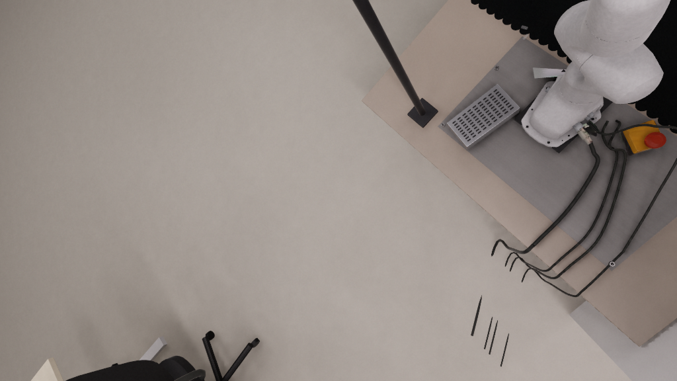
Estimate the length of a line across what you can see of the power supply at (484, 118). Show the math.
Physical span ≈ 11.7 cm
Endpoints: (472, 102), (494, 130)
Span in the image = sqrt((494 - 472)^2 + (130 - 102)^2) = 36 px
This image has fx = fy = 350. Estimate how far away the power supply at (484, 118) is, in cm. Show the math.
Depth = focal length * physical span / span in the image = 350 * 11.7 / 36 = 113.7 cm
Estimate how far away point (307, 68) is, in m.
2.284
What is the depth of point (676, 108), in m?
1.005
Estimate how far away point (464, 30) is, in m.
1.258
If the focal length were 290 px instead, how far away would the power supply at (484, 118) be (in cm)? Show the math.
Depth = focal length * physical span / span in the image = 290 * 11.7 / 36 = 94.2 cm
